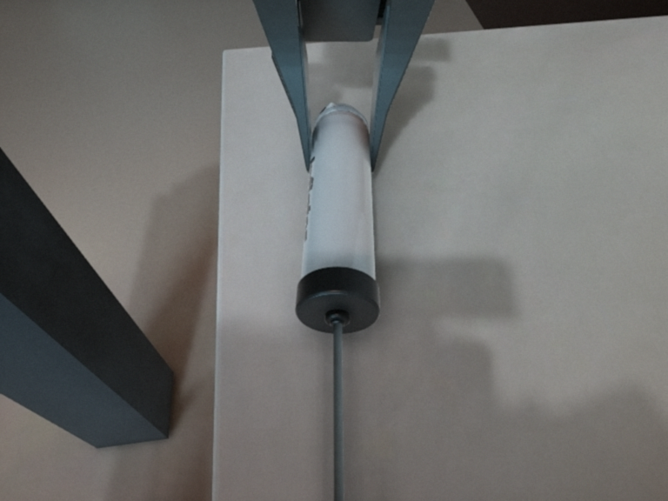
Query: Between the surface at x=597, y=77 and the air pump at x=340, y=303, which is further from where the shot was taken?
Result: the surface at x=597, y=77
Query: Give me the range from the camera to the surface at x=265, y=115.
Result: roughly 31.7 centimeters
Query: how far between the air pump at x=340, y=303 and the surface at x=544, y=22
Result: roughly 158.3 centimeters
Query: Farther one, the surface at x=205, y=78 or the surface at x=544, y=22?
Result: the surface at x=205, y=78
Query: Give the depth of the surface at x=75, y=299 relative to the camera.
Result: roughly 60.8 centimeters
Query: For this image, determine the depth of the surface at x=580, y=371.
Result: roughly 20.6 centimeters
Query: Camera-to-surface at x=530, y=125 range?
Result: roughly 30.9 centimeters
